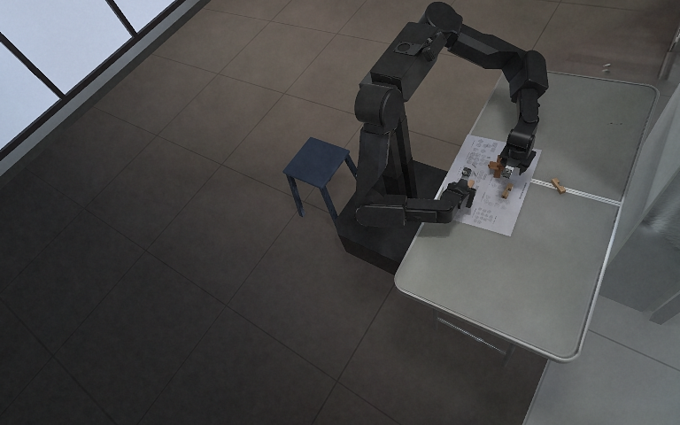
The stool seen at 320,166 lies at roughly 2.15 metres from the camera.
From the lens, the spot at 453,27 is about 1.33 metres away.
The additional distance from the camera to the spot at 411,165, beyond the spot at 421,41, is 0.61 metres.
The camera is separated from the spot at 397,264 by 1.99 metres.
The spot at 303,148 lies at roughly 2.25 metres from the camera.
